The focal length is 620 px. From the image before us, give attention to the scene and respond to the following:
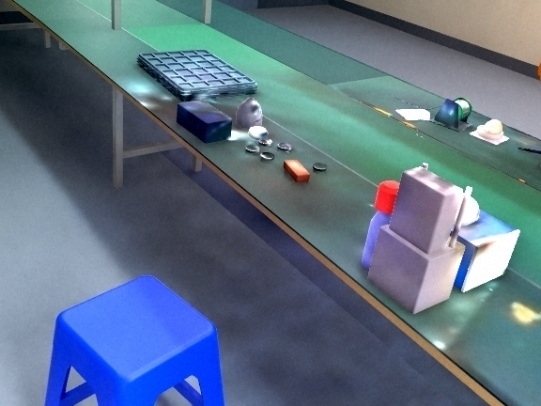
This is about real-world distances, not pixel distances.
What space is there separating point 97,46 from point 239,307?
1.11 meters

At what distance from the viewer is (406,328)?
113.3 centimetres

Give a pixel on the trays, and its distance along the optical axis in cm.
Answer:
(165,69), 207.7 cm

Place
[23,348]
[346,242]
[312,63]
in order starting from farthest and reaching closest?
[312,63] > [23,348] > [346,242]

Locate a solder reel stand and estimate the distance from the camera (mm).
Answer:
(455, 120), 1966 mm

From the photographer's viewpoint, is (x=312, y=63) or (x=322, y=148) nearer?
(x=322, y=148)

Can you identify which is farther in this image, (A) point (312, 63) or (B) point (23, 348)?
(A) point (312, 63)

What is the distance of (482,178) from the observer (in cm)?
168.4

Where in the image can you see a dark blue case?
(200, 122)

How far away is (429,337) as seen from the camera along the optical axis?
3.571 ft

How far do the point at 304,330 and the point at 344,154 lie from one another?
29.54 inches

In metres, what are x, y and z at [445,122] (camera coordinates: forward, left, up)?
(1.988, -0.547, 0.252)

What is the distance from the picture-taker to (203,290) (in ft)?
7.58

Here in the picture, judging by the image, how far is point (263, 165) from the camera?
159.5 centimetres

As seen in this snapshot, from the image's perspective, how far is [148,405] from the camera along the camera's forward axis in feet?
4.47

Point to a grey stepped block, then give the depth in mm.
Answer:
(420,230), 1092 mm

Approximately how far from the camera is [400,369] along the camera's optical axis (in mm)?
2079

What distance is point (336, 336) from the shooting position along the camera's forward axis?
218.0 cm

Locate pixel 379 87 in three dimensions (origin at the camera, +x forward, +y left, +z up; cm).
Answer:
(224.9, -38.9, 41.0)

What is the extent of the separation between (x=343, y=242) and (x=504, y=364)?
402 millimetres

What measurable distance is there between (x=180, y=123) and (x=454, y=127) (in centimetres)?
85.3
